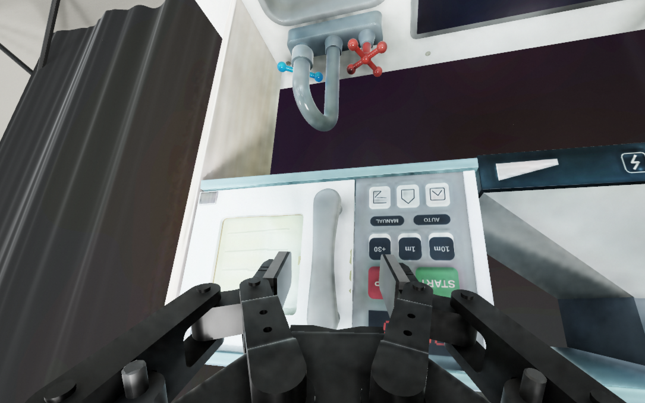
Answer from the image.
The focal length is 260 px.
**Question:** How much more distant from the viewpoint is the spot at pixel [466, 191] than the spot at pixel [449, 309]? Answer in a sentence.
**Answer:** It's 0.080 m deeper.

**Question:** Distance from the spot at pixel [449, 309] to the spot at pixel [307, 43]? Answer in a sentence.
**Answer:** It's about 0.379 m.

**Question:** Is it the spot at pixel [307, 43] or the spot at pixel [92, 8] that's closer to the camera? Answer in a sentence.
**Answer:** The spot at pixel [307, 43] is in front.

